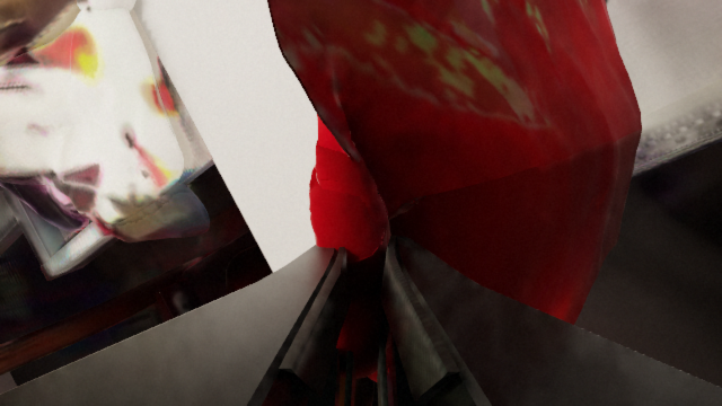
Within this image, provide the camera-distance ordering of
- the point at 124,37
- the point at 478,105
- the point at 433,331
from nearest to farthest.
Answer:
the point at 433,331 → the point at 478,105 → the point at 124,37

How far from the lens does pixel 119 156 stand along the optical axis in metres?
0.601

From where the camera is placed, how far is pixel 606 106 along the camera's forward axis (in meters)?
0.231

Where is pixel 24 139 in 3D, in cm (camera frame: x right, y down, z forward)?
(-40.6, -7.7, 65.9)

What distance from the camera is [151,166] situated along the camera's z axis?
1.923ft

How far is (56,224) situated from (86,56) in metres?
0.296

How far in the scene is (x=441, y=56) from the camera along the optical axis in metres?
0.141

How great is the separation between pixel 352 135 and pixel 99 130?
591 mm

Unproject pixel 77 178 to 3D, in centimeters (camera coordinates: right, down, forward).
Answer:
(-33.8, -2.9, 65.0)

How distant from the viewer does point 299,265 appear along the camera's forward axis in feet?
0.239

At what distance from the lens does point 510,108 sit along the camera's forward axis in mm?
151

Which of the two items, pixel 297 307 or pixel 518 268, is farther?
pixel 518 268

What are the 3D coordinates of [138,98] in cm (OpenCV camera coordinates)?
(-23.0, -10.8, 56.3)

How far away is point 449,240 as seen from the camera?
0.120 metres

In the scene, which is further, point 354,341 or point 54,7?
point 54,7

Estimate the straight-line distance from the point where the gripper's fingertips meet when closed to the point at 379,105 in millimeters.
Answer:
37

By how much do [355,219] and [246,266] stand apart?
3.020 feet

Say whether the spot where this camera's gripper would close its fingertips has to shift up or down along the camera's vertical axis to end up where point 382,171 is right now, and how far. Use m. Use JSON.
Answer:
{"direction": "up", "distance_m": 0.018}

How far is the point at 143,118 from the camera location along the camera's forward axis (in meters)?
0.563

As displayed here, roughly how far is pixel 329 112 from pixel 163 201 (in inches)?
22.85

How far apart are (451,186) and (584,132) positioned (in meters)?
0.094

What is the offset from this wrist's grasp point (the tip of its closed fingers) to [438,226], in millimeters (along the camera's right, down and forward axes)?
(16, -7, 18)

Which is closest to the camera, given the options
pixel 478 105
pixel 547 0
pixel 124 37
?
pixel 478 105

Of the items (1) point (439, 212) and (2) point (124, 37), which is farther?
(2) point (124, 37)

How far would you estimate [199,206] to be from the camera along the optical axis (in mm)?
633

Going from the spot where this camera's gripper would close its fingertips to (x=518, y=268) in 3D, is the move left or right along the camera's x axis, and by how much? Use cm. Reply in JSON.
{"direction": "right", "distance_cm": 4.3}

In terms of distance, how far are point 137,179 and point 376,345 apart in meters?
0.584
